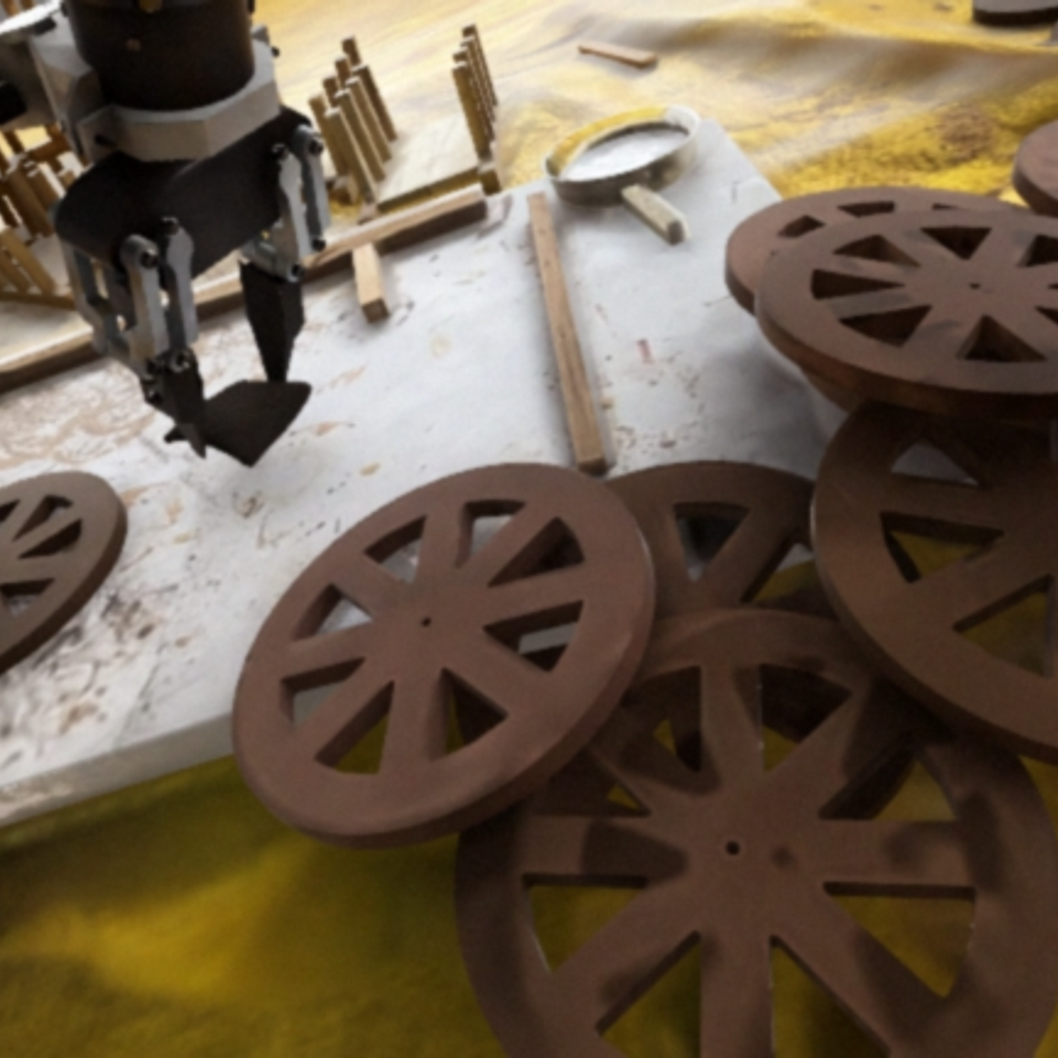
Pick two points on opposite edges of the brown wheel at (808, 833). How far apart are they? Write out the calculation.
Real size ≈ 12.9 cm
Edges: (460, 833), (1055, 833)
Size in pixels = 1055 − 460 = 595 px
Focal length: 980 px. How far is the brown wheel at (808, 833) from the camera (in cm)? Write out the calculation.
Depth = focal length × real size / size in pixels = 980 × 12.9 / 595 = 21.2 cm
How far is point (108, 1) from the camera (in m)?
0.248
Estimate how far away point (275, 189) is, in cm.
33.7
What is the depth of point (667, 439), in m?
0.338
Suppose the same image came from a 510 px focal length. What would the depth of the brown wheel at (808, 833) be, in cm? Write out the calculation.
Depth = focal length × real size / size in pixels = 510 × 12.9 / 595 = 11.1 cm
